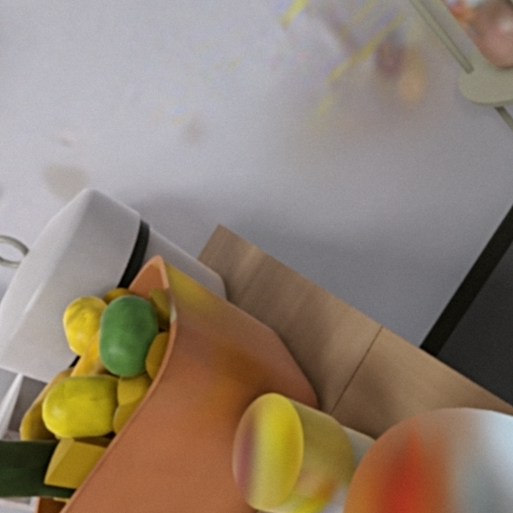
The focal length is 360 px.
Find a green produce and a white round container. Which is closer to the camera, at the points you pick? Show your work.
Green produce: pixel (138, 320), depth ≈ 23.6 cm
White round container: pixel (105, 240), depth ≈ 41.0 cm
Compare the depths: 23.6 < 41.0
Closer: green produce
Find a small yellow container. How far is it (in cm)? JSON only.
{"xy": [308, 447], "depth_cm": 19.9}
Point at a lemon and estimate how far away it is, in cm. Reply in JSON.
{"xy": [95, 403], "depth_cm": 22.9}
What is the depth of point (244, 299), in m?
0.494
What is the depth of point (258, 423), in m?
0.232
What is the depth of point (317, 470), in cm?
19.8
